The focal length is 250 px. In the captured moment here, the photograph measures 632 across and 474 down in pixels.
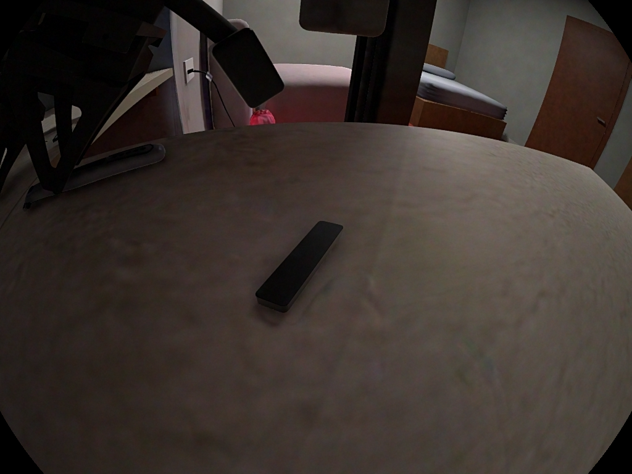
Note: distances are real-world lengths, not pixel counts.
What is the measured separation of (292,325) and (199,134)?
15.1cm

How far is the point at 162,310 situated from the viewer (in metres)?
0.065

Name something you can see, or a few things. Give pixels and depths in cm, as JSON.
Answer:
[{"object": "small black bar", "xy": [286, 294], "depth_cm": 7.0}]

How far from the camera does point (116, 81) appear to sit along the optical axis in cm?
6.7

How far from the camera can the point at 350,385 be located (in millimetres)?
57

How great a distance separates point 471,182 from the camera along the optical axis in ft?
0.465

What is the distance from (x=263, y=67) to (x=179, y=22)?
33.63 inches

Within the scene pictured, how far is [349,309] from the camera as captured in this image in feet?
0.240

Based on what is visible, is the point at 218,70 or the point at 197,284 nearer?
the point at 197,284

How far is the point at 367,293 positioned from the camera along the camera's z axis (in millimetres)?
78

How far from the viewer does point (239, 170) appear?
12.2cm

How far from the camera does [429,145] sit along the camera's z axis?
6.89 inches

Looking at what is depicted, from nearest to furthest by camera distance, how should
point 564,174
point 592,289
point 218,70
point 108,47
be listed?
point 108,47 → point 592,289 → point 564,174 → point 218,70

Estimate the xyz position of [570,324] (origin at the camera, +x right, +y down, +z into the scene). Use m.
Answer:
(0.121, 0.041, 0.068)

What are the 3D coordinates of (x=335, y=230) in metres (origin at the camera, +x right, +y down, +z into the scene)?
(0.007, -0.002, 0.090)

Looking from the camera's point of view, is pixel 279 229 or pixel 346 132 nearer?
pixel 279 229

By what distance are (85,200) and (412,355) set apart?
0.172m
